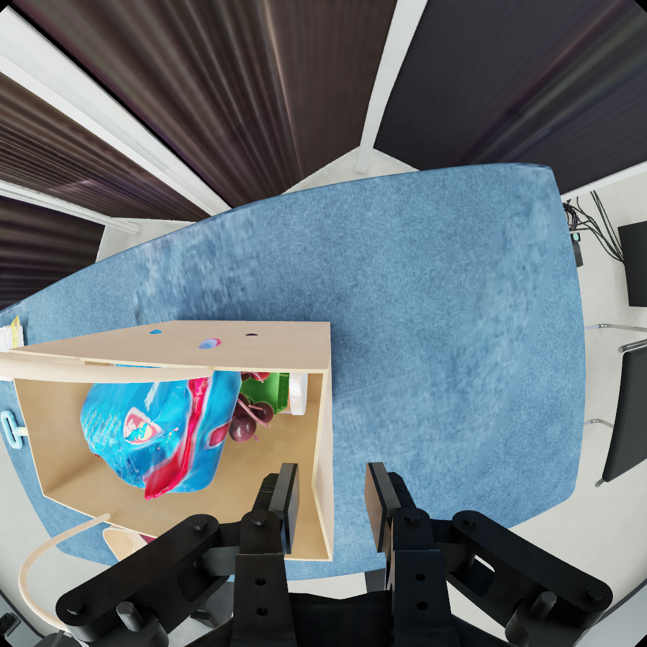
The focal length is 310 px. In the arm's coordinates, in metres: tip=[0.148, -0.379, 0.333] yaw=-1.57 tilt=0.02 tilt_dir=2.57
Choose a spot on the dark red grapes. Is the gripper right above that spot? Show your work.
Dark red grapes: at (249, 419)
Spot straight below the gripper: (328, 367)
Error right in the image ≈ -0.053 m
Error up in the image ≈ 0.002 m
Image right, in the arm's axes = (cos(yaw), sin(yaw)) = (cos(-1.57), sin(-1.57)) = (0.001, -1.000)
Image up, in the arm's axes = (-sin(yaw), cos(yaw)) = (1.000, 0.001)
Move = error right × image right + error up × image up = -0.053 × (0.001, -1.000) + 0.002 × (1.000, 0.001) = (0.002, 0.053) m
New position = tip + move = (0.148, -0.379) + (0.002, 0.053) = (0.150, -0.326) m
Distance to move = √(0.002² + 0.053²) = 0.053 m
Lined up (within 0.02 m)? 0.053 ≥ 0.02, so no
